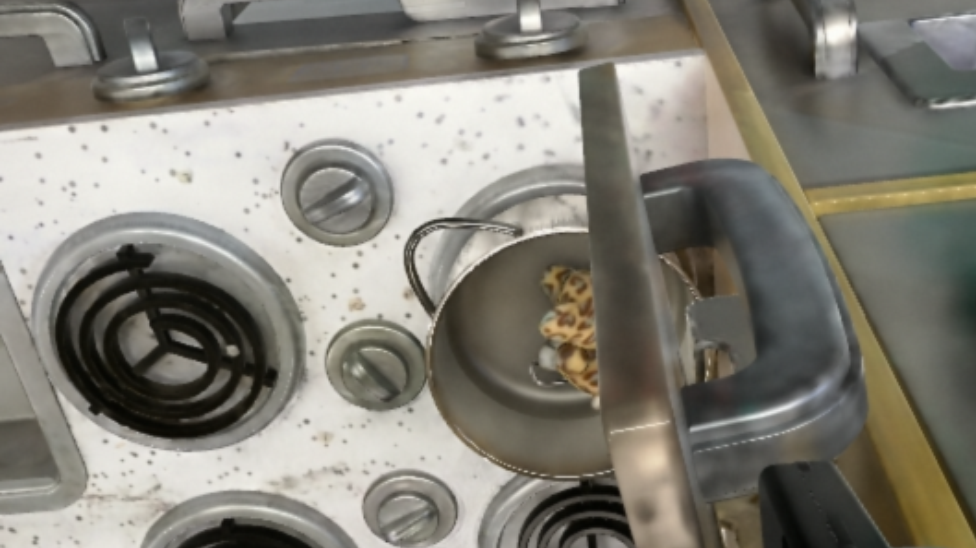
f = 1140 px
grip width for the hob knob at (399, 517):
3 centimetres
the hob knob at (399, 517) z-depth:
64 centimetres
